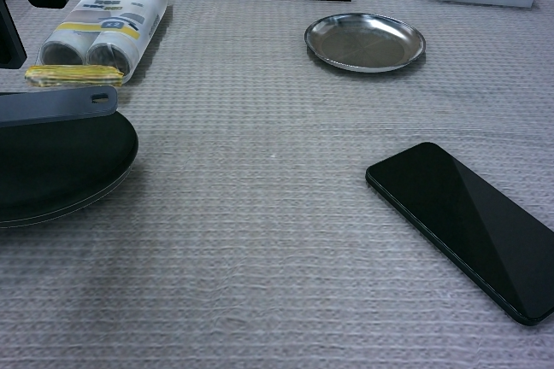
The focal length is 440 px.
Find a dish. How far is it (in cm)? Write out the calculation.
Position in the image: (352, 50)
Endpoints: (306, 42), (425, 42)
Apparent size = 425 - 306 = 119 px
Actual size ≈ 13.5 cm
Distance from the camera = focal length × actual size / apparent size = 440 × 13.5 / 119 = 49.9 cm
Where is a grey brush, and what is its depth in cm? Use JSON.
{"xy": [13, 106], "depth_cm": 28.3}
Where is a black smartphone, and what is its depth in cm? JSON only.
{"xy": [503, 240], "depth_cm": 30.2}
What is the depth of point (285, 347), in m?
0.26
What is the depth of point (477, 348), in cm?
25.7
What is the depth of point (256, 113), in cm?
42.6
